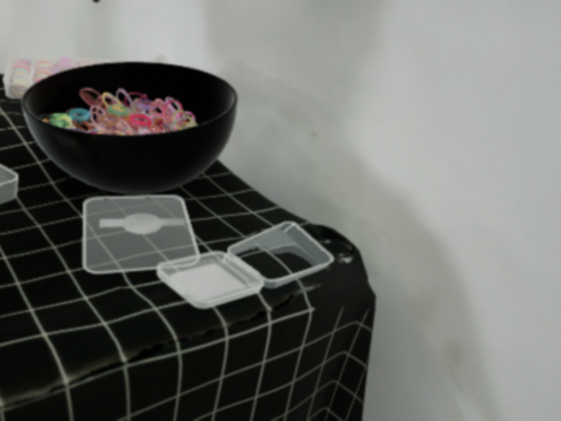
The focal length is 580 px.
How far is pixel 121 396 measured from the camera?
1.075 feet

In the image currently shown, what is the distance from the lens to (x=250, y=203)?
0.515 m

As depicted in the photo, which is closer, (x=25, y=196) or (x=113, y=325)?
(x=113, y=325)

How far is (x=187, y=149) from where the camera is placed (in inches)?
17.69

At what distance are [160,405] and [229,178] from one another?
25.3 centimetres

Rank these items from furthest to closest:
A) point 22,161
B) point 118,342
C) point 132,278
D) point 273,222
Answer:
point 22,161 > point 273,222 > point 132,278 > point 118,342

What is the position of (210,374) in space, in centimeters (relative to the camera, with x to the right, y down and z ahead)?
(-4.4, 10.3, 36.7)

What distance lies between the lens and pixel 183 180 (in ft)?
1.581

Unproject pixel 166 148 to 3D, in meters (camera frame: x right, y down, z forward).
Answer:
(-0.086, -0.047, 0.437)

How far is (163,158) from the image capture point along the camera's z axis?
44.2 cm

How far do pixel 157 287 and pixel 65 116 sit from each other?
7.91 inches

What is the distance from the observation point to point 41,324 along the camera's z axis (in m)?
0.340

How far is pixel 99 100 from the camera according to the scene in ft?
1.864

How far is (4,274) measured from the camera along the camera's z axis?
38.9cm

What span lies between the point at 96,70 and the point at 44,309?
28.5 cm

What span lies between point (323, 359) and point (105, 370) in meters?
0.186

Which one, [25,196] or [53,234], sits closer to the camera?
[53,234]
